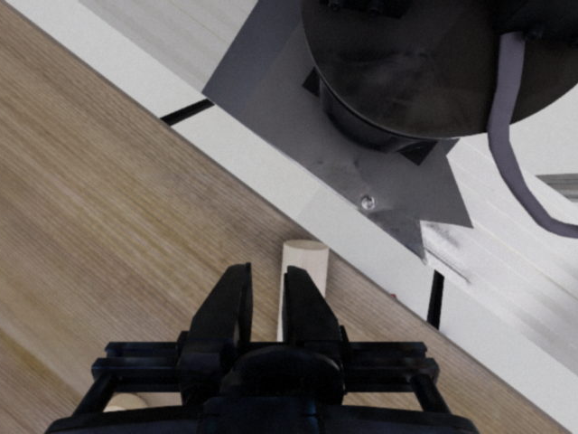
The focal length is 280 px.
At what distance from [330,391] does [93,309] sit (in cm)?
23.2

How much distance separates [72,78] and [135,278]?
0.522ft

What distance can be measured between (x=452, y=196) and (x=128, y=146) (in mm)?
224

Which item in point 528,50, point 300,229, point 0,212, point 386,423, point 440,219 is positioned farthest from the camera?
point 0,212

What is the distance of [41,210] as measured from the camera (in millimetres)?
219

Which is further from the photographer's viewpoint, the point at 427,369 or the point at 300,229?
the point at 300,229

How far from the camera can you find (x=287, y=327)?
3.55 inches

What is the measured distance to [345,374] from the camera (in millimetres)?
82

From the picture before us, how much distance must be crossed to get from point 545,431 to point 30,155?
0.423 metres

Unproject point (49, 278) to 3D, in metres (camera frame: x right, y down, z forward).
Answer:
(-0.202, 0.051, 0.225)

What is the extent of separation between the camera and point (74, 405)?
236 millimetres

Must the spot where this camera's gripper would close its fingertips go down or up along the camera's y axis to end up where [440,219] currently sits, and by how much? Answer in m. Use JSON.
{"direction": "up", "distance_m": 0.030}

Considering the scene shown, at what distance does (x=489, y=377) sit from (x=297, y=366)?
0.194 metres

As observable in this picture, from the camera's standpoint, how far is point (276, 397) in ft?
0.213

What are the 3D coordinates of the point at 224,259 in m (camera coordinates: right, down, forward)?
(-0.049, 0.031, 0.206)

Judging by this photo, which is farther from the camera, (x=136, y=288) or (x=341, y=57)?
(x=136, y=288)

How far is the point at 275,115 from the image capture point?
0.178 m

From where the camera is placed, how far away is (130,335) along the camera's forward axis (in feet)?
0.729

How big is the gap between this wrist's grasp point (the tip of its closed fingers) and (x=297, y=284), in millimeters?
24

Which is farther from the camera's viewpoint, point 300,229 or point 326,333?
point 300,229

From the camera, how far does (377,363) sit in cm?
8.2

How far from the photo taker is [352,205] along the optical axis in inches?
7.09

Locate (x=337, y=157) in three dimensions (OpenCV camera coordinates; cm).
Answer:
(3.0, -3.7, 17.7)

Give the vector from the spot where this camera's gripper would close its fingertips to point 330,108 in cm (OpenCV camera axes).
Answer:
(3.3, -9.2, 3.2)

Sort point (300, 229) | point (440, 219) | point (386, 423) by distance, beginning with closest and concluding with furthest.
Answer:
1. point (386, 423)
2. point (440, 219)
3. point (300, 229)

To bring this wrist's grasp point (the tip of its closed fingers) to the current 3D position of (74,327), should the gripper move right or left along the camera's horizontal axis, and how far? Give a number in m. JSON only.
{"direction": "left", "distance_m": 0.172}

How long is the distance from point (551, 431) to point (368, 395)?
0.117m
